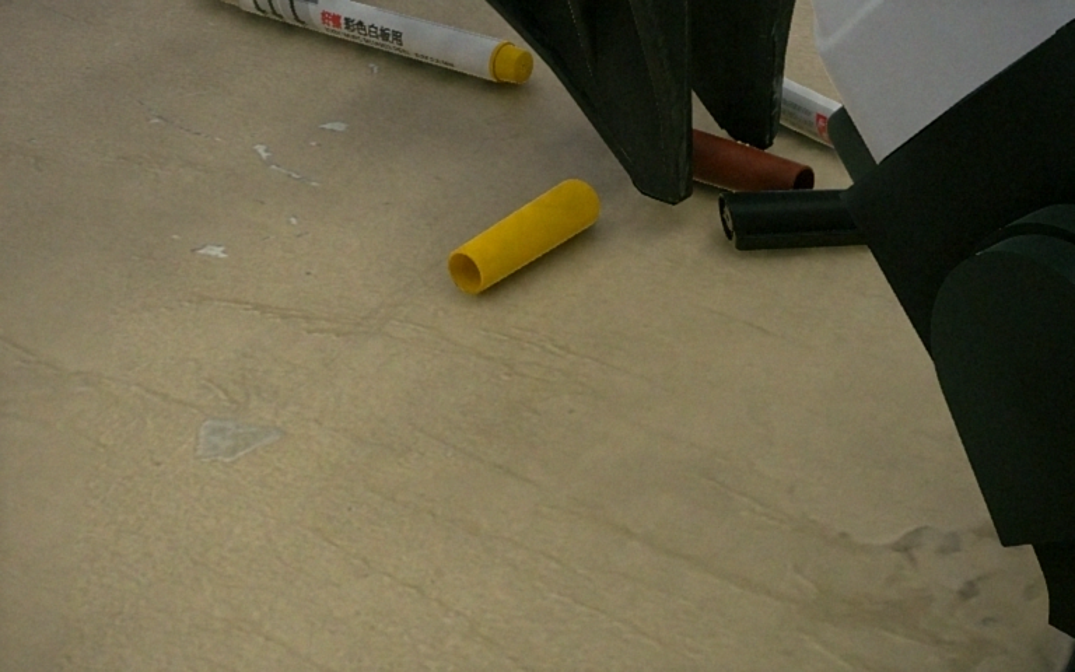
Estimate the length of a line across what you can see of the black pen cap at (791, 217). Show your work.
True span ≈ 1.4 cm
Opposite edges: (791, 190), (793, 249)
Span in pixels = sqrt((793 - 791)^2 + (249 - 190)^2) = 59 px
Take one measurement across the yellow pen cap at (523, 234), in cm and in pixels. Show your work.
True span ≈ 1.1 cm
Opposite edges: (511, 215), (537, 257)
Span in pixels = sqrt((537 - 511)^2 + (257 - 215)^2) = 49 px
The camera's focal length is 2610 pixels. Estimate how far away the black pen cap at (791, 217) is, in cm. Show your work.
Depth = focal length * true span / span in pixels = 2610 * 1.4 / 59 = 61.9 cm
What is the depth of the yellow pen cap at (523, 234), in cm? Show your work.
Depth = focal length * true span / span in pixels = 2610 * 1.1 / 49 = 58.6 cm
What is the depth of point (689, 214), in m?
0.618
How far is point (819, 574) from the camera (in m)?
0.488
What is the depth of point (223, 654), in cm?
47.5
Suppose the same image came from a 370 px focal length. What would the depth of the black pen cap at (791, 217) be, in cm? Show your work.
Depth = focal length * true span / span in pixels = 370 * 1.4 / 59 = 8.8 cm
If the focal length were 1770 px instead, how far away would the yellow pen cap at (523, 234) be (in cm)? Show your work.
Depth = focal length * true span / span in pixels = 1770 * 1.1 / 49 = 39.7 cm
